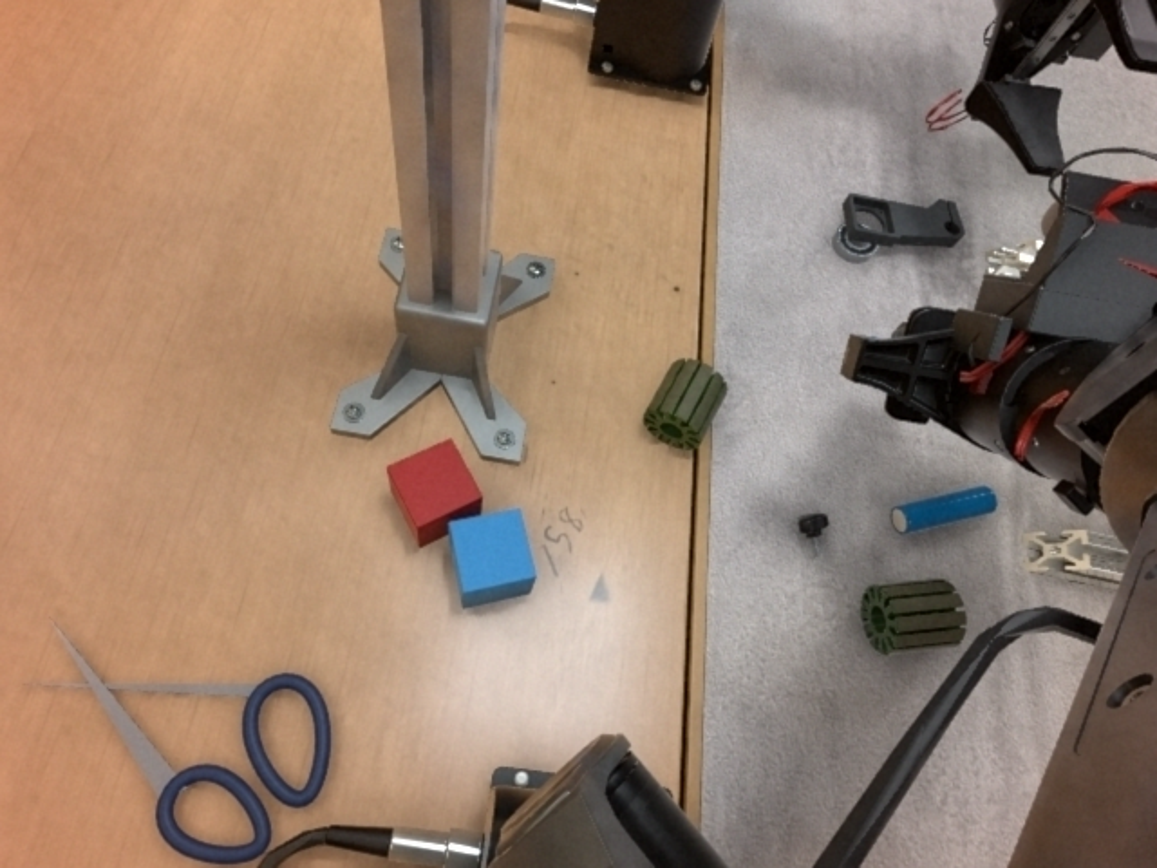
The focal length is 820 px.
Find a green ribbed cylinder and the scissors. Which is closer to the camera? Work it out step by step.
Green ribbed cylinder: at (687, 402), depth: about 49.6 cm
Scissors: at (167, 825), depth: about 40.0 cm
Comparison: 40.0 < 49.6
Answer: scissors
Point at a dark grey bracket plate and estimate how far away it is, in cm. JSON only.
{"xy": [930, 225], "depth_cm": 60.7}
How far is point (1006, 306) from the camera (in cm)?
33.7
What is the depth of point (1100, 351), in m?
0.297
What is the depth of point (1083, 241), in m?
0.310
